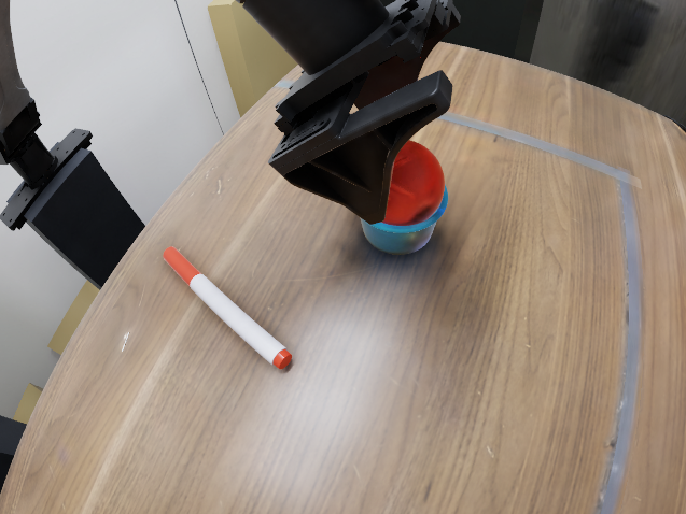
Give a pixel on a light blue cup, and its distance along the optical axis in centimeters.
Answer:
[392, 242], 27.1 centimeters

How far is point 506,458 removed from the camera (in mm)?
196

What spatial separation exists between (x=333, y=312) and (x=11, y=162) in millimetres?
516

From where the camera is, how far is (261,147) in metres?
0.38

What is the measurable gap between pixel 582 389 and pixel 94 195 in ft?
2.14

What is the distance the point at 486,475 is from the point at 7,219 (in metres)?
0.66

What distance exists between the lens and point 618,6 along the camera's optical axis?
0.93 meters

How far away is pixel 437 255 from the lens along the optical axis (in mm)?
285

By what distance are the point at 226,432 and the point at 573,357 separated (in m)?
0.26

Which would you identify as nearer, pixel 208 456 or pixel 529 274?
pixel 208 456

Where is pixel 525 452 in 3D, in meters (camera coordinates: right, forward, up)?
(0.121, 0.196, -0.134)

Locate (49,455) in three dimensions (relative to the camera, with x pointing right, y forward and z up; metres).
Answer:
(-0.265, 0.210, -0.177)

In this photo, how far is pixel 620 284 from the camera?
0.821 ft

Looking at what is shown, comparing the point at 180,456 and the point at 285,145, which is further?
the point at 180,456

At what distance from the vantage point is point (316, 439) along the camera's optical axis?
218 mm

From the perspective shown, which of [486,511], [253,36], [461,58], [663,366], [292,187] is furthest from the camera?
[253,36]

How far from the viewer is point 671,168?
12.58 inches

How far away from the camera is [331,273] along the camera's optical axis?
286mm
